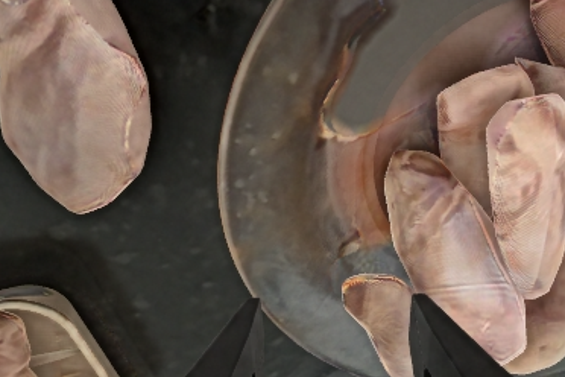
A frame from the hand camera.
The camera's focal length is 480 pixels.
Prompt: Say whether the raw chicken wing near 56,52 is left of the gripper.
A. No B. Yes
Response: B.

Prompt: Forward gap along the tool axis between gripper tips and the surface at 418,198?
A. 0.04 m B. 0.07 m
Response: B.

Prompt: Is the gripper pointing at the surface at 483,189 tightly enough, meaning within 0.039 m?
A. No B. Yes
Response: A.

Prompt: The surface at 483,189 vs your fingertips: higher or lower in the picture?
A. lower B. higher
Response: B.

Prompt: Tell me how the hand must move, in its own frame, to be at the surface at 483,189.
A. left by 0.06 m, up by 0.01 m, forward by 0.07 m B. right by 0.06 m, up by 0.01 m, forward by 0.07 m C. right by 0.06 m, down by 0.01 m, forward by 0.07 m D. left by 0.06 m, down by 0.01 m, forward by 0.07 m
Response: C.

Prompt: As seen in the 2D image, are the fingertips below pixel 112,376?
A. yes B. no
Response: B.

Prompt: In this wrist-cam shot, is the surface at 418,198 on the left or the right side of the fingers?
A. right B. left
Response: A.

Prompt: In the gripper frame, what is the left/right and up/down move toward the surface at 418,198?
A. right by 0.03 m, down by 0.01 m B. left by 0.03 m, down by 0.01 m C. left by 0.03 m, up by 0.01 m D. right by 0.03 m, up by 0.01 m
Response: A.

